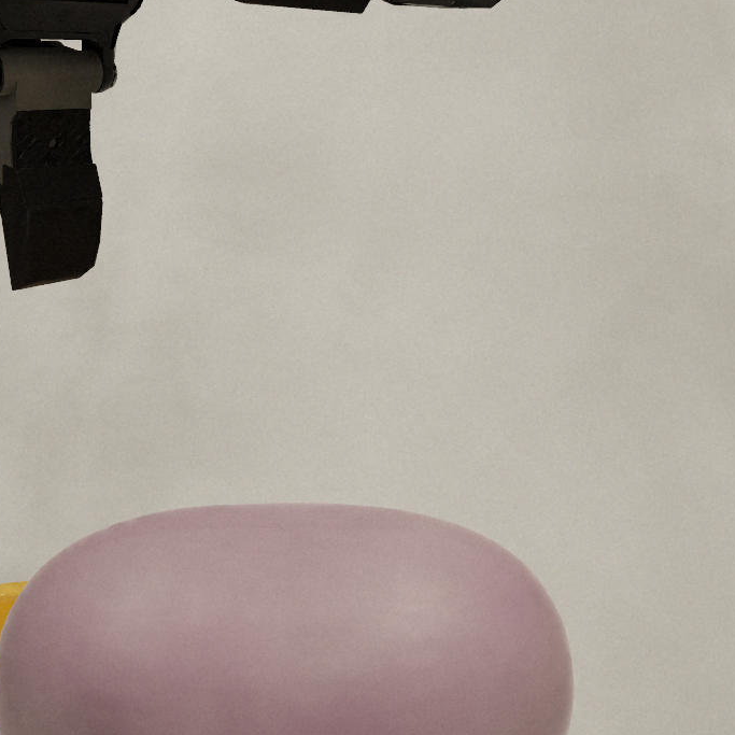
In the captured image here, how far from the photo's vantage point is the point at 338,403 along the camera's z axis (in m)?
0.410

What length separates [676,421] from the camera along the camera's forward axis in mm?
411

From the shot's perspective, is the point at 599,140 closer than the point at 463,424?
No

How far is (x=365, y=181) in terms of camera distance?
495 millimetres

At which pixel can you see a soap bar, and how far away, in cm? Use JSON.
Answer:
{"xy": [218, 640], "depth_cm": 8.7}

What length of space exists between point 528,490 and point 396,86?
238 mm

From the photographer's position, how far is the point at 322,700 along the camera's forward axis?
0.087 meters

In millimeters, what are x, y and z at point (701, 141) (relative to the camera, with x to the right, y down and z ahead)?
(153, -103, 524)

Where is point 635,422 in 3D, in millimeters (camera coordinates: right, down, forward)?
(96, 20, 410)

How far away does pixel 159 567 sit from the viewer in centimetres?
9.1

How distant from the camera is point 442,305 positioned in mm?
446

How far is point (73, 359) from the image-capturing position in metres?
0.418

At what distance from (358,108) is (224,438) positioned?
20.3 cm

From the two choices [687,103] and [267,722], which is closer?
[267,722]

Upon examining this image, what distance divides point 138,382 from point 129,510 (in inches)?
2.23

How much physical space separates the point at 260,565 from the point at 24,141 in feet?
0.664

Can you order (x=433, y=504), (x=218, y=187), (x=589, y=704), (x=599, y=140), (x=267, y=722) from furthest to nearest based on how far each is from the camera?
(x=599, y=140)
(x=218, y=187)
(x=433, y=504)
(x=589, y=704)
(x=267, y=722)

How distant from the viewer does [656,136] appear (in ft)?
1.723
